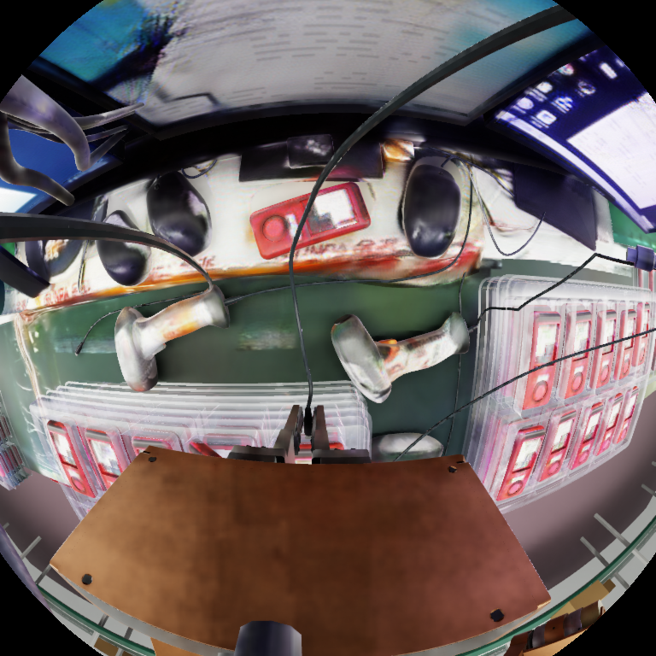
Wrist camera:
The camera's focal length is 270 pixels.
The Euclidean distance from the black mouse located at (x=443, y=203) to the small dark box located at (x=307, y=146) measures 141 millimetres.
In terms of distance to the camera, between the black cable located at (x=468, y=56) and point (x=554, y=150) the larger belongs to point (x=554, y=150).
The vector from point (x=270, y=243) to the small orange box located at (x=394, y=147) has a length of 163 millimetres.
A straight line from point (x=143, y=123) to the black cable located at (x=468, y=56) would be 244 millimetres long.
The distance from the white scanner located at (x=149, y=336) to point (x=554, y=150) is 490 millimetres.
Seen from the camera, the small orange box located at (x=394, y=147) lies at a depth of 234 millimetres.
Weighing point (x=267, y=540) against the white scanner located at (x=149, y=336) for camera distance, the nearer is point (x=267, y=540).
